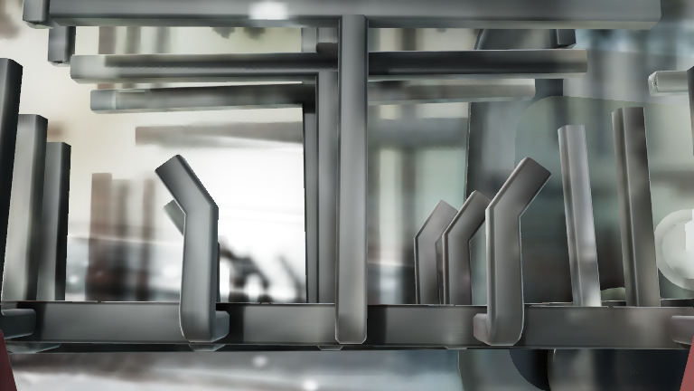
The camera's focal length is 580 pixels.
Between pixel (x=581, y=349) and pixel (x=211, y=226), what's closest to the camera?
A. pixel (x=211, y=226)
B. pixel (x=581, y=349)
Answer:
A
Identify whichever of pixel (x=389, y=330) and pixel (x=168, y=357) lies farther from the camera.
A. pixel (x=389, y=330)
B. pixel (x=168, y=357)
Answer:
B
which one closer to camera, pixel (x=391, y=120) or pixel (x=582, y=380)?
A. pixel (x=582, y=380)
B. pixel (x=391, y=120)
Answer:
B
depth of pixel (x=674, y=14)
A. 0.40 m
B. 0.19 m
C. 0.28 m
Answer:
A
What distance separates pixel (x=389, y=330) from pixel (x=391, y=120)?
A. 0.14 m
B. 0.65 m
C. 0.30 m
Answer:
A
How far apart are pixel (x=674, y=14) and pixel (x=581, y=349) in real space, point to point?
A. 0.09 m
B. 0.24 m
C. 0.15 m
D. 0.05 m
Answer:
B
